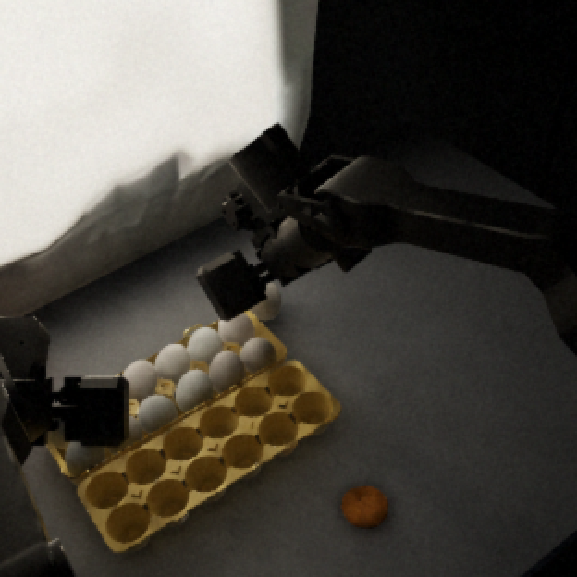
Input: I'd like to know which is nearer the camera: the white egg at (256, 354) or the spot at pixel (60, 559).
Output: the spot at pixel (60, 559)
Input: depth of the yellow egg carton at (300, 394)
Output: 0.819 meters
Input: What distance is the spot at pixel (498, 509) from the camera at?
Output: 0.756 meters
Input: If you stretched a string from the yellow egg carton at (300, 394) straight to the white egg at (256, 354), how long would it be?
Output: 0.066 meters
